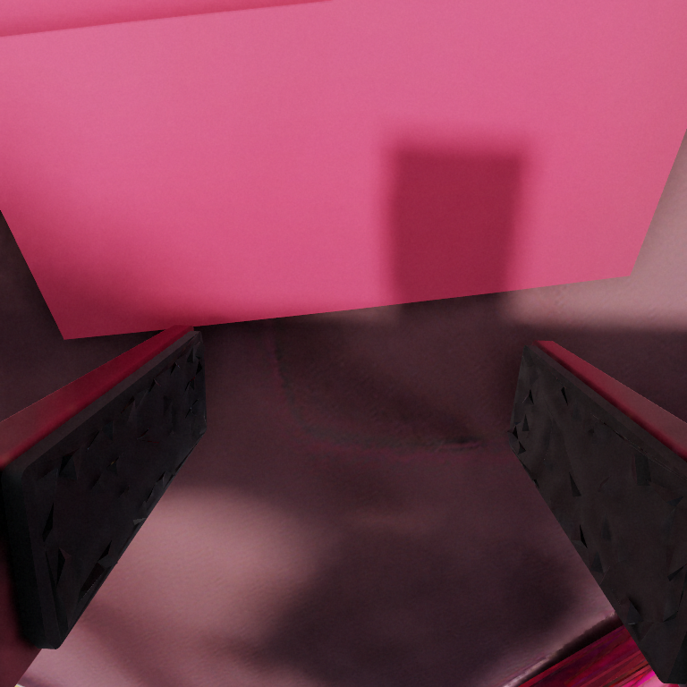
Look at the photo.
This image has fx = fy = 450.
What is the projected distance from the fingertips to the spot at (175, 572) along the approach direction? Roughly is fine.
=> 3 centimeters
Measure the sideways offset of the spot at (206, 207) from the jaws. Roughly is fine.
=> Left 3 centimeters
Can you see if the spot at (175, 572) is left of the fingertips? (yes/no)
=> Yes
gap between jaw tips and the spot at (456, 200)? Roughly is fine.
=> 4 centimeters
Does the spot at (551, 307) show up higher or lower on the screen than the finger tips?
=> Higher
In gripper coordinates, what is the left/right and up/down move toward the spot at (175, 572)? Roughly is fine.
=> Left 6 centimeters, down 8 centimeters
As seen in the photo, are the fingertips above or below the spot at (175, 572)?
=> Above
